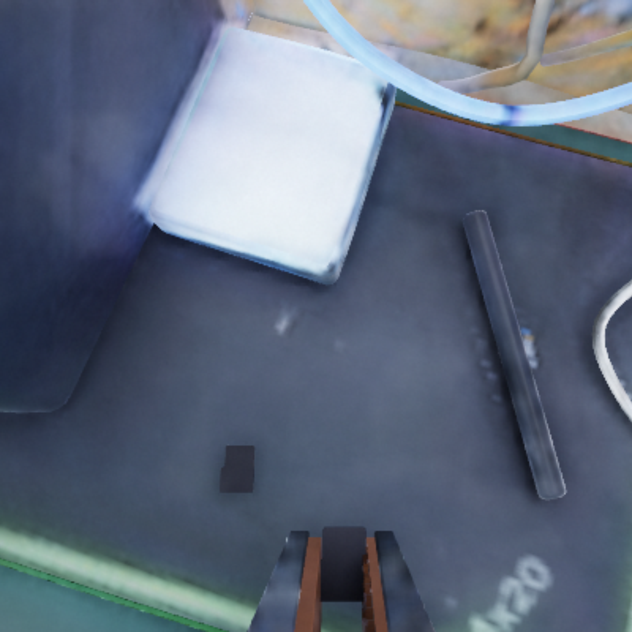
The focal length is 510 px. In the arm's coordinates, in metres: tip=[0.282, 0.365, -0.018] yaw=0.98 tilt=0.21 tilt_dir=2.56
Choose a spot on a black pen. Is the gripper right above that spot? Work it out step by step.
Black pen: pixel (533, 428)
Where the gripper would land: (342, 535)
Offset right in the image ~ 0.061 m
Offset up in the image ~ 0.034 m
Image right, in the arm's axes = (cos(yaw), sin(yaw)) = (cos(0.98), sin(0.98)) = (0.557, 0.830)
Image up, in the arm's axes = (-sin(yaw), cos(yaw)) = (-0.830, 0.557)
Move = offset right * image right + offset up * image up = 0.061 * (0.557, 0.830) + 0.034 * (-0.830, 0.557) = (0.006, 0.070) m
New position = tip + move = (0.282, 0.365) + (0.006, 0.070) = (0.288, 0.435) m
Distance to move = sqrt(0.006**2 + 0.070**2) = 0.070 m
Lined up (within 0.02 m)? 0.070 >= 0.02, so no
